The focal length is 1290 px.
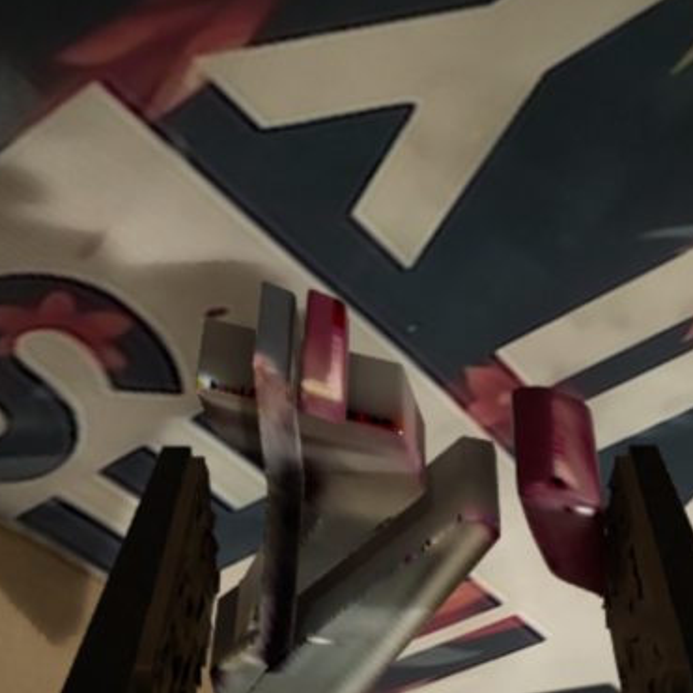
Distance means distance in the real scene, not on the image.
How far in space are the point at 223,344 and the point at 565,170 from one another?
0.058m

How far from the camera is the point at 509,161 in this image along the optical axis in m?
0.185

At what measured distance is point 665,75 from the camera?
0.174 m

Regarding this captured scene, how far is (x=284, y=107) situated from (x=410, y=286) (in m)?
0.038

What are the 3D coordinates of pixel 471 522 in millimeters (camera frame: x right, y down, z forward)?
(17, 23, 170)

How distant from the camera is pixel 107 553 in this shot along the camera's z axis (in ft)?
0.844

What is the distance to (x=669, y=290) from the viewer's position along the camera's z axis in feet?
0.663

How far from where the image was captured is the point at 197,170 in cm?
18.8

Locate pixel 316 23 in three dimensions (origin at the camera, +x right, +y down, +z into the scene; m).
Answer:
(-0.004, -0.042, 0.171)

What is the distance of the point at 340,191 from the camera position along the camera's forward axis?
190 mm

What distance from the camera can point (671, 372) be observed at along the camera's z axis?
0.707ft

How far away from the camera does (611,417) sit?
224 millimetres

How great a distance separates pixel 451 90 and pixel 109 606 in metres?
0.082

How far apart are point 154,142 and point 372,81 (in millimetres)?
33

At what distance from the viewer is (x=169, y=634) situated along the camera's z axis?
0.151 meters

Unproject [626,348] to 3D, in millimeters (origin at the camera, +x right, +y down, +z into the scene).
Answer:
(46, 0, 212)

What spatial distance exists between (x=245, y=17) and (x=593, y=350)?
8.1 cm

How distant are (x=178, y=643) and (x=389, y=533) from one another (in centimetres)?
4.0
